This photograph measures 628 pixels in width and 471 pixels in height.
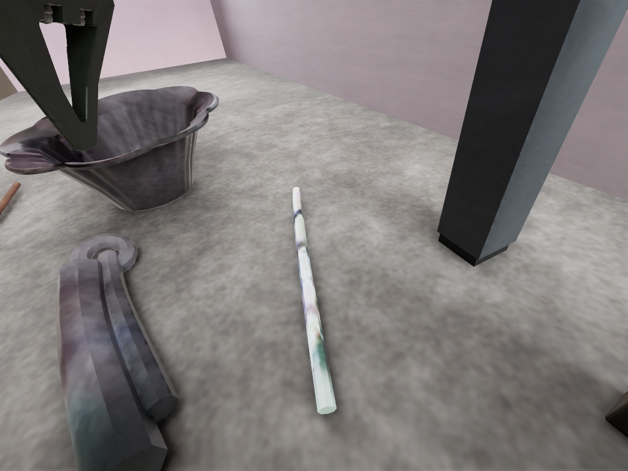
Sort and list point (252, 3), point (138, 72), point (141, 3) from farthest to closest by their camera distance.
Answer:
point (138, 72)
point (141, 3)
point (252, 3)

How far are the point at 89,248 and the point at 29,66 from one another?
0.588 feet

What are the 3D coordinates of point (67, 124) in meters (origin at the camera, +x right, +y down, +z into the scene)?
(-0.128, -0.058, 0.143)

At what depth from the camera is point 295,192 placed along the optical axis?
1.056 feet

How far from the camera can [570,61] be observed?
135 millimetres

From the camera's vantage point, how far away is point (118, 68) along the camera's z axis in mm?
1473

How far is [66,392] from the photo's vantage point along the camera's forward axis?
15.2 cm

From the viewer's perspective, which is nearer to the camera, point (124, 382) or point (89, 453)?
point (89, 453)

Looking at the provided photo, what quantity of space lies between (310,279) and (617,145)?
0.315 m

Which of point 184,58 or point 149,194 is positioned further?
point 184,58

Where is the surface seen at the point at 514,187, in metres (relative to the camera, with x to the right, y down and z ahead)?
(0.130, -0.031, 0.178)

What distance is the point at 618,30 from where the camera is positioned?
23.2 cm

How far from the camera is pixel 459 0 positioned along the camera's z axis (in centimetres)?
33.8

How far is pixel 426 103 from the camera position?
1.450 ft

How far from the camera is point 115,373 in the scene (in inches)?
6.07

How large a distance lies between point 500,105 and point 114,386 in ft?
0.870

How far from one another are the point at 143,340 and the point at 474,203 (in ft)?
0.802
